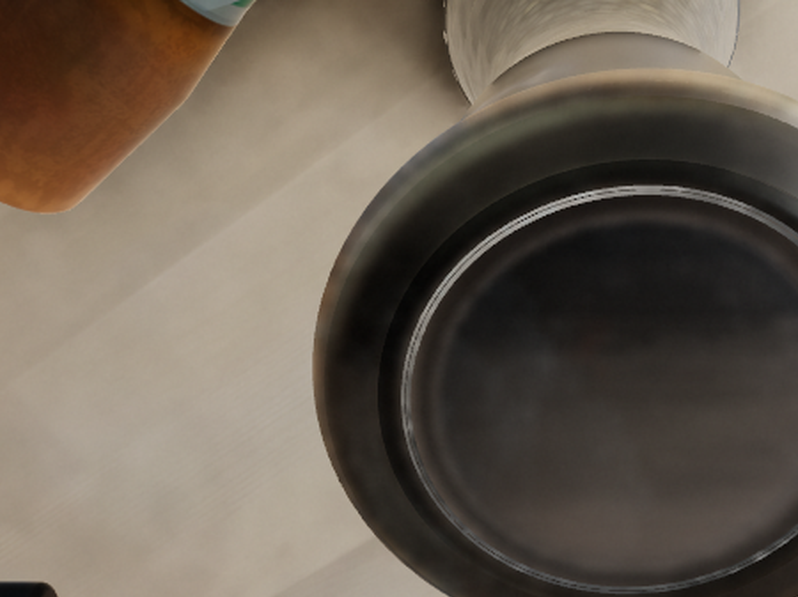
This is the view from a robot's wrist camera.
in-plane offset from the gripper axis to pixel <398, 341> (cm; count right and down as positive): [-2.0, -1.5]
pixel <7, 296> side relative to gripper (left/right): left
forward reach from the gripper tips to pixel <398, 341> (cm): 1.8
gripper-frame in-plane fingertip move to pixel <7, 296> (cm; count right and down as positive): [-15.3, 6.3]
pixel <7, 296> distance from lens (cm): 32.0
